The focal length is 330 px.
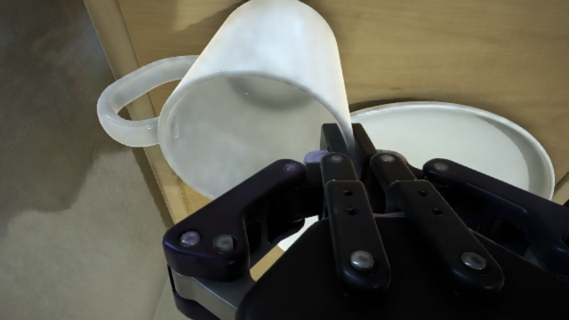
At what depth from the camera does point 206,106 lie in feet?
0.664

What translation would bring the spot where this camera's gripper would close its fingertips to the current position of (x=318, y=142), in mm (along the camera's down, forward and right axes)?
(0, 31, -9)

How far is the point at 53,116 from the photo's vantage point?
0.329 meters

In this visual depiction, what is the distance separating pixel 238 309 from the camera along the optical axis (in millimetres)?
75

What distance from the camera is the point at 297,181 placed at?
11.8 centimetres

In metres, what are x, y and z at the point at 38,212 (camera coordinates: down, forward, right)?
(0.051, 0.319, -0.237)

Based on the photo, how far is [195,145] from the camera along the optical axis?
187mm

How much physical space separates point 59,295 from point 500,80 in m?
0.460

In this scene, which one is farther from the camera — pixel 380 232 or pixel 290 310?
pixel 380 232

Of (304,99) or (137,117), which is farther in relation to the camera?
(137,117)

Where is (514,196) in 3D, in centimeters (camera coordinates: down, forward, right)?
(1.2, 10.6, 7.4)

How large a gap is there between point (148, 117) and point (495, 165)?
30.1cm

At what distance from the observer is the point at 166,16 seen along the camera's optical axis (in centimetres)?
22.0

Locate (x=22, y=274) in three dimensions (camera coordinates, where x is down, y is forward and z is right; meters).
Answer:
(0.106, 0.305, -0.242)

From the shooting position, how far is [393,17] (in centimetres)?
20.8

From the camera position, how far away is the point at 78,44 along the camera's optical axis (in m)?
0.356

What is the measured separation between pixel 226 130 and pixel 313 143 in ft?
0.187

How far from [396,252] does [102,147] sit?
1.370 ft

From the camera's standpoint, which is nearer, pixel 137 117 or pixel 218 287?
pixel 218 287

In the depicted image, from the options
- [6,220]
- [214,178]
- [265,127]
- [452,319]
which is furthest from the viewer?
[6,220]

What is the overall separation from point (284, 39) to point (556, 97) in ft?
0.706

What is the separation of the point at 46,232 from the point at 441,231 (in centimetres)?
37.6

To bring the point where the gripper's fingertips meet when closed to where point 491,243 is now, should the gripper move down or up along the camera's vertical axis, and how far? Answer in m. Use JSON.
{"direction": "down", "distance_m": 0.033}

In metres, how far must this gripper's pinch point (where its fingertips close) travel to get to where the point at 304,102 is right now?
0.075

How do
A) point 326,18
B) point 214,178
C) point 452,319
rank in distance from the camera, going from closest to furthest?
1. point 452,319
2. point 214,178
3. point 326,18

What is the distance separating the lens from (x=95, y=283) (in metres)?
0.419

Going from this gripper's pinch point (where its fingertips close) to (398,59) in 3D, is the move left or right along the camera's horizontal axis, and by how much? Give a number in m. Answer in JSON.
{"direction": "right", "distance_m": 0.049}
